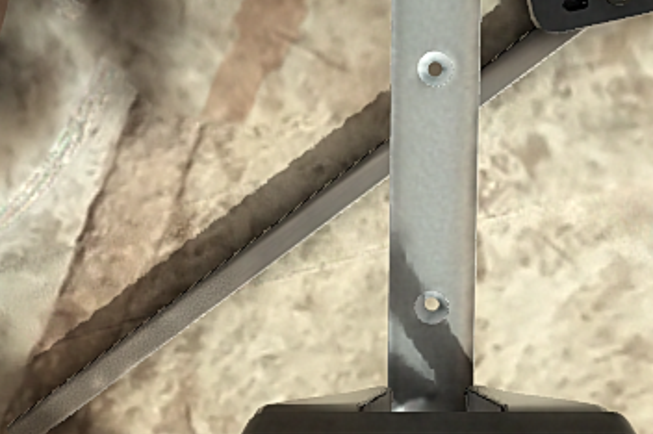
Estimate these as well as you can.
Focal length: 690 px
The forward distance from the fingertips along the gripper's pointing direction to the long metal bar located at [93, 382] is 113 mm.
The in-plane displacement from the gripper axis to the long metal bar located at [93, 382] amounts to 151 mm left and 41 mm down.
